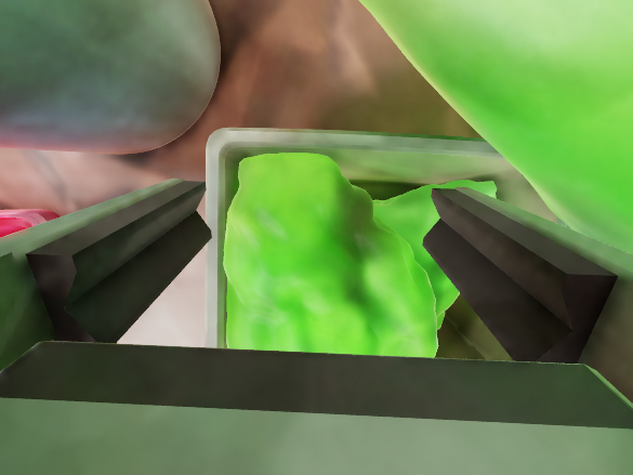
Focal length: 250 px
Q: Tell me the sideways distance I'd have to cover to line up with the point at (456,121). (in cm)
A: right by 13.1 cm
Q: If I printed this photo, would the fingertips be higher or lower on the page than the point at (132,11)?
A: lower
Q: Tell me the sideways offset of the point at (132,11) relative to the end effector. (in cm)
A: left by 9.0 cm
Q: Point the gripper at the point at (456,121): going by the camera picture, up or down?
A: up
